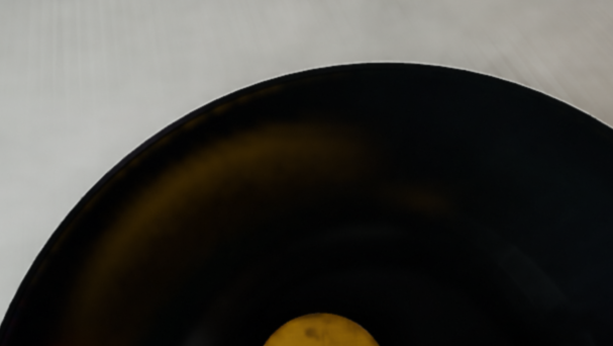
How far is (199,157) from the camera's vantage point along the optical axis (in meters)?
0.202

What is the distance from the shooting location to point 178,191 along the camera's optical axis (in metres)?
0.207

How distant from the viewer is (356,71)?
184mm

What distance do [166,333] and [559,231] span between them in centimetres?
10.7

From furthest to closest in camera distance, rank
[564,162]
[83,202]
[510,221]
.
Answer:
[510,221] > [564,162] > [83,202]

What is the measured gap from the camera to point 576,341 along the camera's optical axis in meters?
0.228

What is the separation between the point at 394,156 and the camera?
0.221 meters

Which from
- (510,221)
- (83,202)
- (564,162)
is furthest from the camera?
(510,221)

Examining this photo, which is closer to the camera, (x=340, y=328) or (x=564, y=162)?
(x=564, y=162)

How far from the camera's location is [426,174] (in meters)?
0.224

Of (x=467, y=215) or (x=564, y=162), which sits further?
(x=467, y=215)

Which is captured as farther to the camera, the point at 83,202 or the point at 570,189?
the point at 570,189

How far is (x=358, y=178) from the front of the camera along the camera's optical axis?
22.7 centimetres

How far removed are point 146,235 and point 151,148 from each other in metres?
0.035

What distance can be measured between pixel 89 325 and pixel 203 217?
3.9cm

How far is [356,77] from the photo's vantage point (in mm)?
188

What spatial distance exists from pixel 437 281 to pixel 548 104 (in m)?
0.074

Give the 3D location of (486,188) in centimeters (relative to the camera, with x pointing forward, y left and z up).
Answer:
(22.2, -4.7, -0.4)

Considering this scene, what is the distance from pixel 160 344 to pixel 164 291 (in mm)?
15

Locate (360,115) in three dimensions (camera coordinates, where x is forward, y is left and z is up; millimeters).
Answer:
(207, -13, 14)

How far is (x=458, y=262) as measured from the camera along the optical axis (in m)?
0.238

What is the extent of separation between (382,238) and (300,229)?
0.023 metres

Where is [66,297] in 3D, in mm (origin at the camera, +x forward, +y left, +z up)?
(196, 56, -29)
